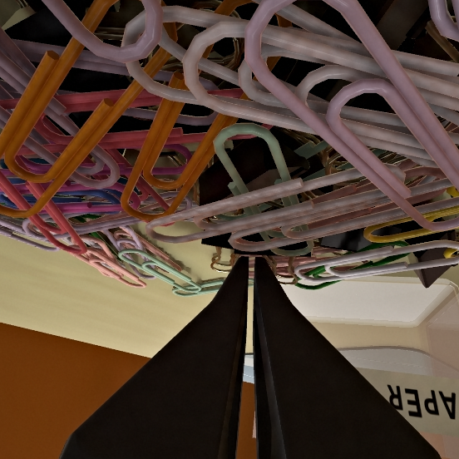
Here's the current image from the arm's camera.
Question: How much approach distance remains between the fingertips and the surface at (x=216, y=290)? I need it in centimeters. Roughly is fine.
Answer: 3 centimeters

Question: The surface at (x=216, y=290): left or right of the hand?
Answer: Left

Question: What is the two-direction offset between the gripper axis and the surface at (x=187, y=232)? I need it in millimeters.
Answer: Left 22 millimeters; up 12 millimeters

